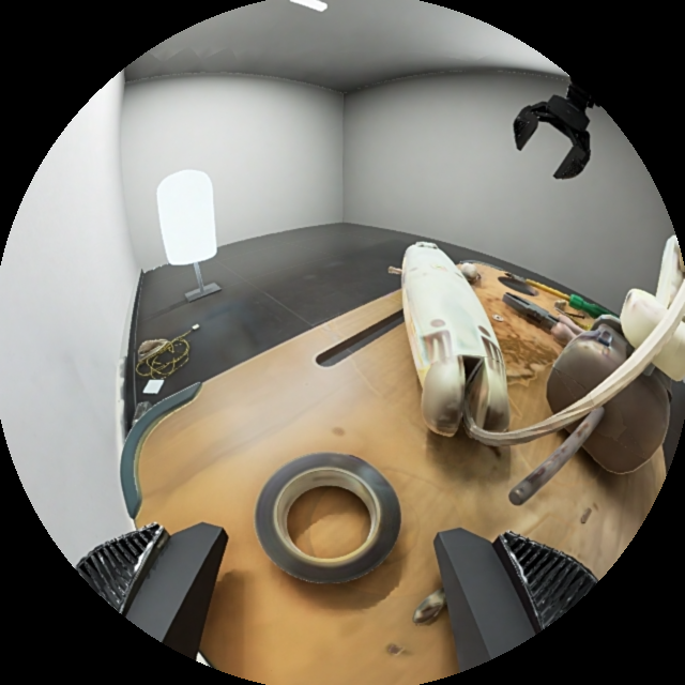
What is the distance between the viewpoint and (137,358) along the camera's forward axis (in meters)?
0.944

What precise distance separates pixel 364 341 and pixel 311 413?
937mm

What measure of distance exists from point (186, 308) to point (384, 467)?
5.490 ft

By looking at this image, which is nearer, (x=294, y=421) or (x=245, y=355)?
(x=294, y=421)

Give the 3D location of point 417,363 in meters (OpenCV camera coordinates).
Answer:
(0.044, 0.012, 0.137)

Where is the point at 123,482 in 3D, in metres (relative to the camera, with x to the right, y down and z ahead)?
(-0.122, 0.078, 0.079)

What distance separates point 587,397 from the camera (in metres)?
0.041

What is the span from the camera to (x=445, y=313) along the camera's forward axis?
0.464 ft

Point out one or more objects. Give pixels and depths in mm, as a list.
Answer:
- small crumpled scrap (434, 598): 50 mm
- white plastic appliance housing (453, 349): 114 mm
- pink handled pliers (559, 326): 189 mm
- tape roll (293, 486): 86 mm
- green handled screwdriver (574, 303): 269 mm
- cream white cable (571, 417): 45 mm

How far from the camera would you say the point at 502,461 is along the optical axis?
0.102m

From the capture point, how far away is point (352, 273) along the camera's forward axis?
1.798 m

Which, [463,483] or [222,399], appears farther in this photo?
[222,399]

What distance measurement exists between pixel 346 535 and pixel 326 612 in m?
0.037

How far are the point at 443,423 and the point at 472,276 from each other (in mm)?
290

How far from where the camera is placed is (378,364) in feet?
0.563

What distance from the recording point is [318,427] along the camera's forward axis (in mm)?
128

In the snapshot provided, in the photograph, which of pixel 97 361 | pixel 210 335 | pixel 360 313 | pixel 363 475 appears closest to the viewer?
pixel 363 475

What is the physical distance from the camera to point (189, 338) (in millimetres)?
1086
